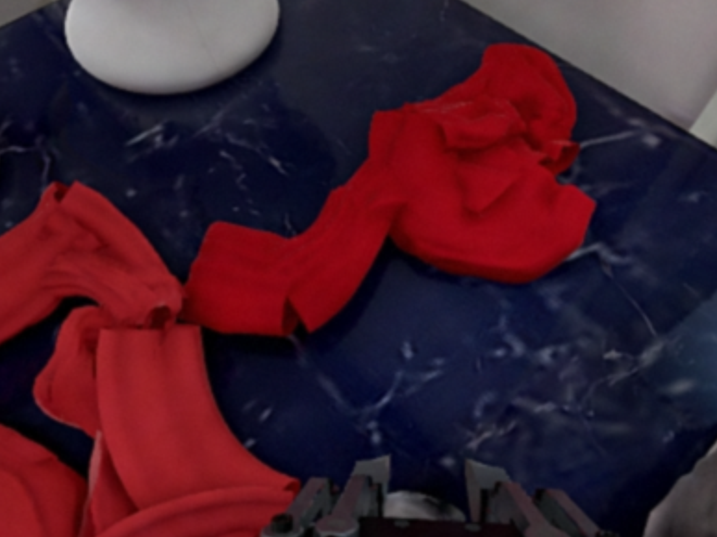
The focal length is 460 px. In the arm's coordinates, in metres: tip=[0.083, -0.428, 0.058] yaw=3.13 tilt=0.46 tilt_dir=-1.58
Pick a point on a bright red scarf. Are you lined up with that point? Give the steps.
Bright red scarf: at (462, 149)
Going straight down, the gripper lands at: (425, 462)
Offset right in the image ~ 0.017 m
Offset up in the image ~ 0.175 m
Image right, in the arm's axes = (cos(yaw), sin(yaw)) = (cos(3.13), sin(3.13)) = (-1.000, 0.012)
Image up, in the arm's axes = (-sin(yaw), cos(yaw)) = (-0.012, -1.000)
Move = offset right * image right + offset up * image up = 0.017 * (-1.000, 0.012) + 0.175 * (-0.012, -1.000) = (-0.019, -0.175) m
Goal = tip + move = (0.083, -0.428) + (-0.019, -0.175) = (0.064, -0.603) m
Distance to move = sqrt((-0.019)**2 + (-0.175)**2) = 0.176 m
Lined up (within 0.02 m)? 0.176 >= 0.02, so no
